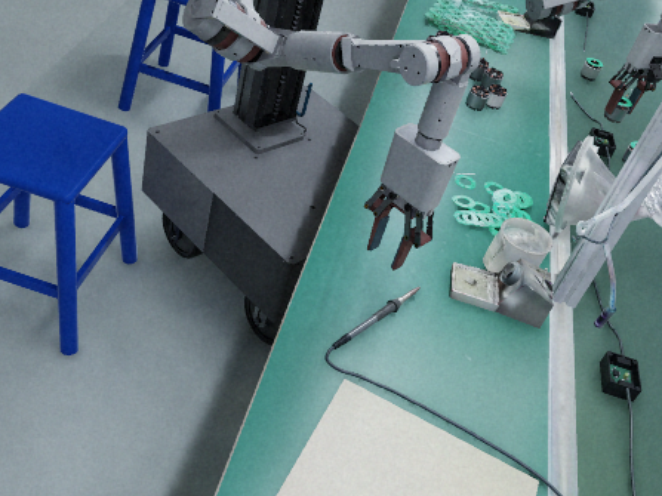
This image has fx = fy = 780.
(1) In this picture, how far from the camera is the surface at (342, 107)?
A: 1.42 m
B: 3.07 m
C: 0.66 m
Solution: B
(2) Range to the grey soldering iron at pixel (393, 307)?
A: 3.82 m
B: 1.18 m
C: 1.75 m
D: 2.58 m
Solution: B
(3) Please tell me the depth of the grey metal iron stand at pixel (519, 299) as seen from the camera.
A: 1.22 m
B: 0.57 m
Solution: A
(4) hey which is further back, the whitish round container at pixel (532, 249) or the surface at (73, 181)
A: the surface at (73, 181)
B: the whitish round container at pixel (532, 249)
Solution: A
